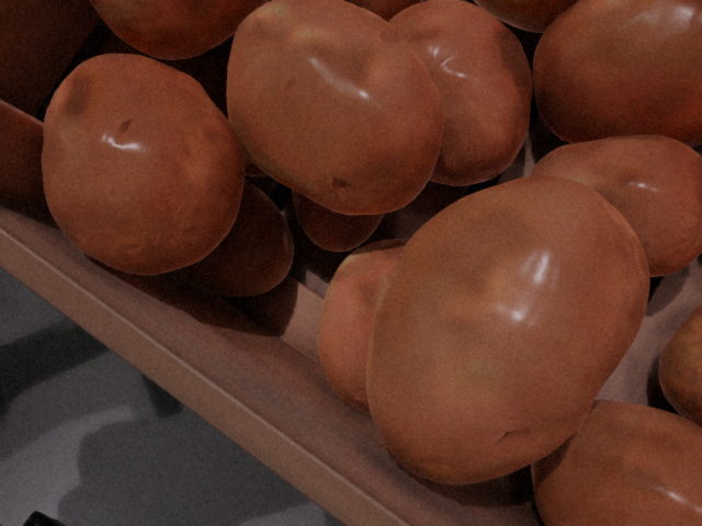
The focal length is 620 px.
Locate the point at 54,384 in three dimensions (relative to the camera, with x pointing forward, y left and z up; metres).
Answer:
(0.646, 0.307, -0.126)

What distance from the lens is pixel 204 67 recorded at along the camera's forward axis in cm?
22.7

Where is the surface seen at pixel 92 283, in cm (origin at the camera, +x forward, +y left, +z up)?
(15.6, 6.4, -0.5)

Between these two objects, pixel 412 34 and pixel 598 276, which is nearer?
pixel 598 276

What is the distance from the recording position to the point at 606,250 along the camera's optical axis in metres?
0.139

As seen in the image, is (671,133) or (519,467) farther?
(671,133)

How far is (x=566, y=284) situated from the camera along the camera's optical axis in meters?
0.135

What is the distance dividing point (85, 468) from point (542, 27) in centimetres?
57.2

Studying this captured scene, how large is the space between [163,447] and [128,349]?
0.523 m

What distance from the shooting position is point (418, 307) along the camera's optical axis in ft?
0.482

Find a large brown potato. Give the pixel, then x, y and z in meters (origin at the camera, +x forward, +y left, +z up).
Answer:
(494,398), at (0.137, -0.031, -0.030)

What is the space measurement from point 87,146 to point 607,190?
151 millimetres

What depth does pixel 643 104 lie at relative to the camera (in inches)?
7.85

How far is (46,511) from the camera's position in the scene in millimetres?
582

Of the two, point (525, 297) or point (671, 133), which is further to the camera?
point (671, 133)

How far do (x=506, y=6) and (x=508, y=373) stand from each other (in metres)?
0.154

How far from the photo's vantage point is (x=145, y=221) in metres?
0.166

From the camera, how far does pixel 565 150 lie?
211mm
